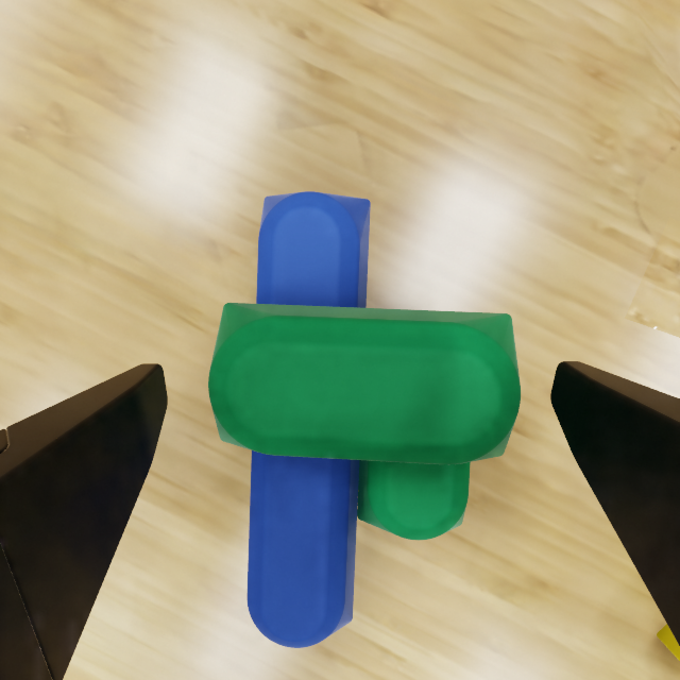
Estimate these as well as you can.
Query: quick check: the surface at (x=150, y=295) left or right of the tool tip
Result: Left.
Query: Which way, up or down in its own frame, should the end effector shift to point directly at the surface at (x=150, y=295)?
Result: Down.
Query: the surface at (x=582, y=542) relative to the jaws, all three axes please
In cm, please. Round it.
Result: Right 11 centimetres; down 12 centimetres; forward 6 centimetres.
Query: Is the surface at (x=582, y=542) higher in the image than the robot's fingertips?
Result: No.
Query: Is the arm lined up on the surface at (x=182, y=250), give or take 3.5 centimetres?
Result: No.
